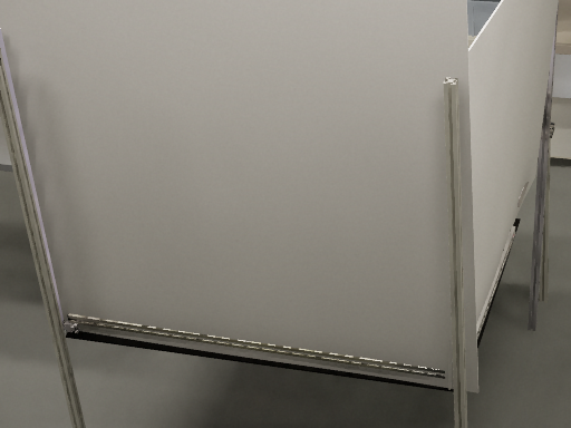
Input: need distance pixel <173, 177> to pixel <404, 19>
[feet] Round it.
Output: 3 feet
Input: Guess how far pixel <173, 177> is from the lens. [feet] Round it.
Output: 13 feet
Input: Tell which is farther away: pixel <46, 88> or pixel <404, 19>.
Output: pixel <46, 88>
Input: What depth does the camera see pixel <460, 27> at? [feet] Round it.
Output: 11 feet
